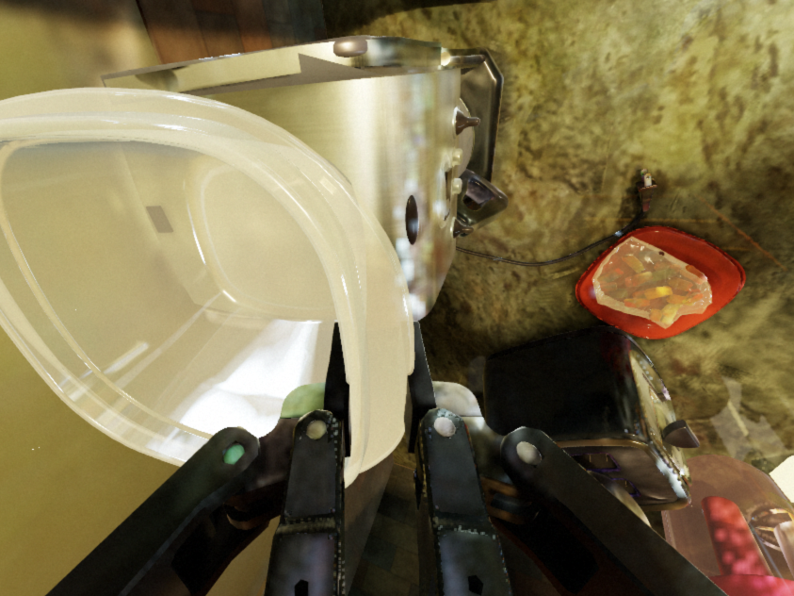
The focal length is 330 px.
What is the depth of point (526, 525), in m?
0.083
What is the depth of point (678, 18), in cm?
34.1
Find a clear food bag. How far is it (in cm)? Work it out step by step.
Pixel: (671, 285)
Edge pixels: (640, 316), (668, 253)
Apparent size = √((668 − 640)² + (316 − 253)²) = 69 px
Physical size ≈ 9.7 cm
Distance = focal length × physical size ÷ apparent size = 330 × 9.7 ÷ 69 = 46.4 cm
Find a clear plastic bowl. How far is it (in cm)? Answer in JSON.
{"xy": [79, 192], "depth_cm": 14.3}
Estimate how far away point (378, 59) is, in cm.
18.0
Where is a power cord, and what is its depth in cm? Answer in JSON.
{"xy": [645, 190], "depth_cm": 40.2}
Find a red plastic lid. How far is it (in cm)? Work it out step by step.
Pixel: (676, 242)
Edge pixels: (617, 241), (699, 323)
Apparent size = √((699 − 617)² + (323 − 241)²) = 116 px
Physical size ≈ 16.2 cm
Distance = focal length × physical size ÷ apparent size = 330 × 16.2 ÷ 116 = 46.1 cm
